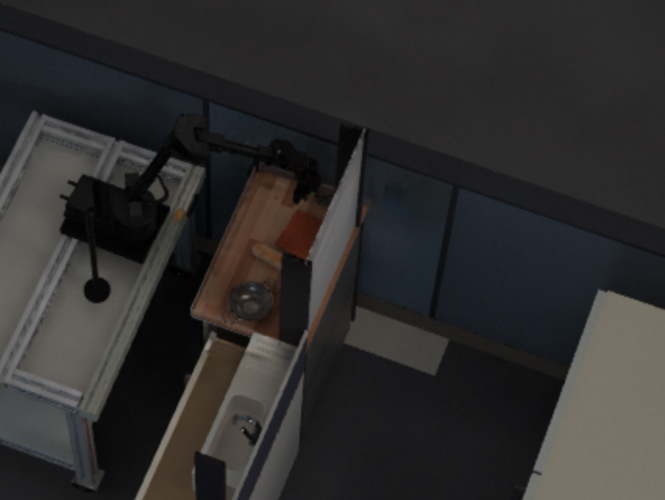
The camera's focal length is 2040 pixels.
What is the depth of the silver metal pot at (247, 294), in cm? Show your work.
Real size ≈ 9.8 cm
Edges: (227, 303), (273, 303)
Apparent size = 273 - 227 = 46 px
Distance = focal length · real size / apparent size = 2040 · 9.8 / 46 = 434.6 cm
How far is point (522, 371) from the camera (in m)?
4.941
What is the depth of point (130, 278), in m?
4.519
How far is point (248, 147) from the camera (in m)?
4.282
